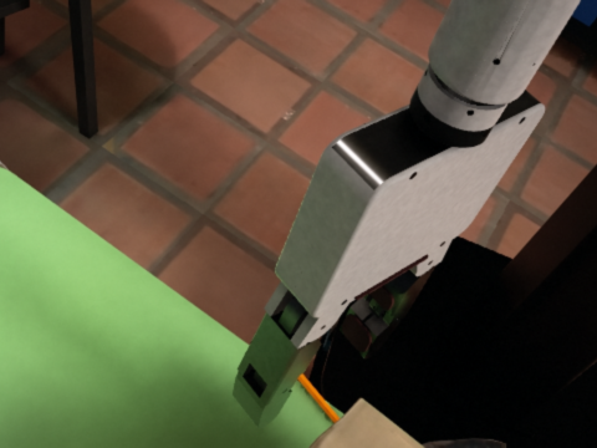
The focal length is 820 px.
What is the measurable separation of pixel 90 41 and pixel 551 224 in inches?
36.26

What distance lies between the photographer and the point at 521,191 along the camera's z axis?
2060 mm

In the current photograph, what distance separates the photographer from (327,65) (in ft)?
6.999

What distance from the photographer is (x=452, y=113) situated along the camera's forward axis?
1.417 feet

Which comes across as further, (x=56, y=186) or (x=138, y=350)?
(x=56, y=186)

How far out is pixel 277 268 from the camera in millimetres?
507

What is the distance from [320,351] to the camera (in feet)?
4.739

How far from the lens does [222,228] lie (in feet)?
5.668

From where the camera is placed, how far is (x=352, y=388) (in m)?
1.279

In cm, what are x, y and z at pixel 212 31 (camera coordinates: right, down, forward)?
(-21.9, -48.7, 208.4)

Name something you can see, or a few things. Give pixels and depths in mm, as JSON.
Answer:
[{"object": "orange stick", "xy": [331, 413], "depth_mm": 757}]

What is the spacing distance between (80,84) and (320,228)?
1294 mm

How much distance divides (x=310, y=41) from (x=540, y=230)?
114.9 centimetres

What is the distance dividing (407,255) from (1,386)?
14.77 inches

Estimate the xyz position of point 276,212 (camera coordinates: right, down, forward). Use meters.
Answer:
(-0.047, -0.026, 1.796)

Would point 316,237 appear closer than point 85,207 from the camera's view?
Yes

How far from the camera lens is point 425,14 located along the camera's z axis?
238.8 centimetres

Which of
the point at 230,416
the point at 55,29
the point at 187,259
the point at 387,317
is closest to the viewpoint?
the point at 387,317
